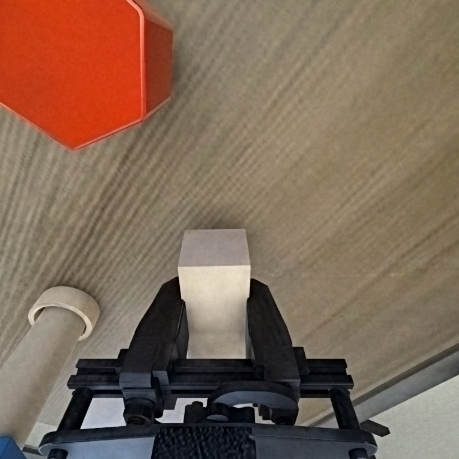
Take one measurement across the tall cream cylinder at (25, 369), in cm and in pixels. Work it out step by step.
Real size ~ 3.0 cm
Edge pixels: (7, 360), (55, 385)
Apparent size = sqrt((55 - 7)**2 + (385 - 360)**2) = 54 px
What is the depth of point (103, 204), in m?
0.164
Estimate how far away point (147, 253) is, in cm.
18.3
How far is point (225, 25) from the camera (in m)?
0.119
